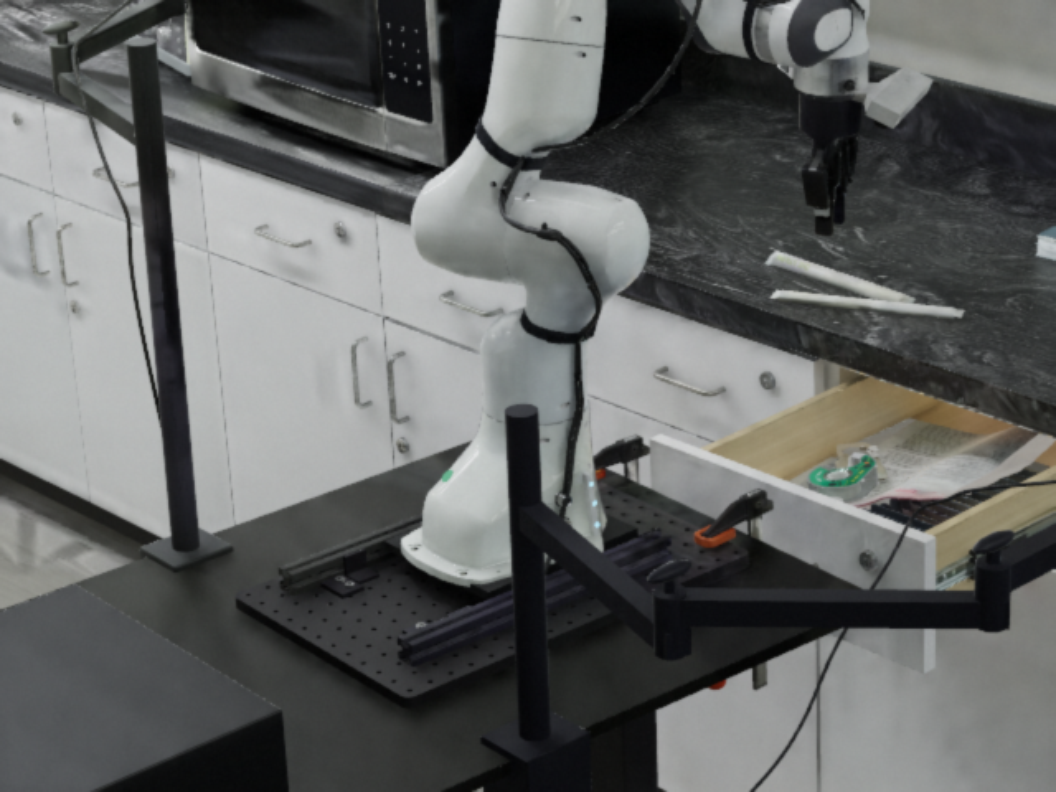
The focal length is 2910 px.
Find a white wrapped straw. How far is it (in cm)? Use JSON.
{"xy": [786, 297], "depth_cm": 356.2}
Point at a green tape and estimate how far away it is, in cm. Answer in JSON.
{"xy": [843, 485], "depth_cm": 335.7}
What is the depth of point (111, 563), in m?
4.95
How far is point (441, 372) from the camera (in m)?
4.08
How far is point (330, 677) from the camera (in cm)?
290.1
